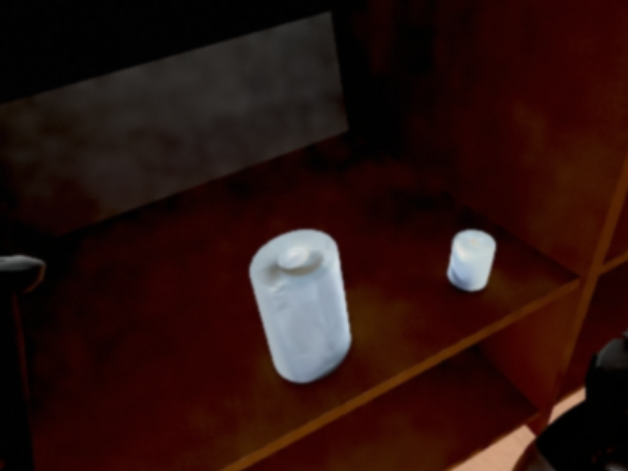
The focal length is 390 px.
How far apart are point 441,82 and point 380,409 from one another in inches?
27.27

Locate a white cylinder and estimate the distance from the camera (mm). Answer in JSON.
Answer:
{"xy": [464, 269], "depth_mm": 560}

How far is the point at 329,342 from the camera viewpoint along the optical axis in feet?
1.66

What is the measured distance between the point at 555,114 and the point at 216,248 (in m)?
0.63

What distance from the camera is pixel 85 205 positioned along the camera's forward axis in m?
1.01

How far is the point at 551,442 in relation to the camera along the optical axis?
604 millimetres

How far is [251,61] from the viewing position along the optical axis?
997 mm

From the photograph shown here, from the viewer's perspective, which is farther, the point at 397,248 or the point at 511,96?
the point at 397,248

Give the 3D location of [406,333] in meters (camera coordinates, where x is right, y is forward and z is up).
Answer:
(0.134, 0.557, -0.141)

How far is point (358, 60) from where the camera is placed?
3.133 feet

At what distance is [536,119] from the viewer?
21.46 inches

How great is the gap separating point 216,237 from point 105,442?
0.43 metres

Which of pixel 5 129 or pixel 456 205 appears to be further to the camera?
pixel 5 129

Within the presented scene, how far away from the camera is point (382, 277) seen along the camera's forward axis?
657 millimetres

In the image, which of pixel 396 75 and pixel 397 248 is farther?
pixel 396 75

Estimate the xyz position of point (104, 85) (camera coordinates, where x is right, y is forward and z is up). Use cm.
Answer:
(-46.7, 90.4, 33.4)

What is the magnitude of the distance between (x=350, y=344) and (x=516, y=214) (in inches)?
14.02

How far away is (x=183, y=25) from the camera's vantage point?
10.1 cm
